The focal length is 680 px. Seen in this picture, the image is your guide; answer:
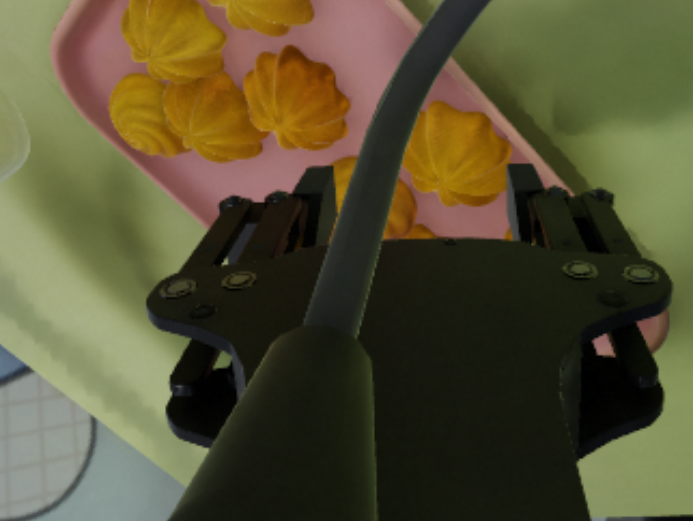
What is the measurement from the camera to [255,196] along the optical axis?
31.1cm

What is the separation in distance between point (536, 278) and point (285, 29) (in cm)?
14.4

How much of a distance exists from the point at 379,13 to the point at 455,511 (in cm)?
16.4

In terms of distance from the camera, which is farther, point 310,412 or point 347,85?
point 347,85

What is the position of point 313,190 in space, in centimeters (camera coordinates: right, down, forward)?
(-0.8, -1.8, 17.4)

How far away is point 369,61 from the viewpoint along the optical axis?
0.222 meters

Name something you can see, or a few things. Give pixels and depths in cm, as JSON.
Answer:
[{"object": "brown star cookie", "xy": [300, 121], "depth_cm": 23.8}]

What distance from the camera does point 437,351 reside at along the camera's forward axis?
103mm

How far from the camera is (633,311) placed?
0.350ft

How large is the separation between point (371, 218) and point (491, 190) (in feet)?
0.621

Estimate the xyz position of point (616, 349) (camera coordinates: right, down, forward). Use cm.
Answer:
(5.1, 1.6, 12.8)

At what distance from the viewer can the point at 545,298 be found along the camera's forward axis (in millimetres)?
112

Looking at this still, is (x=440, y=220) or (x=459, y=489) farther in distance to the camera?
(x=440, y=220)

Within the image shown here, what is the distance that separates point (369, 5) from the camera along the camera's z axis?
205 mm

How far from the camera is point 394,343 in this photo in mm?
106

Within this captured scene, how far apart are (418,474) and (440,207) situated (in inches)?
7.23

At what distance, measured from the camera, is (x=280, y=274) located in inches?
5.02

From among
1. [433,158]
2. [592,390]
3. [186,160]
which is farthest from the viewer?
[186,160]
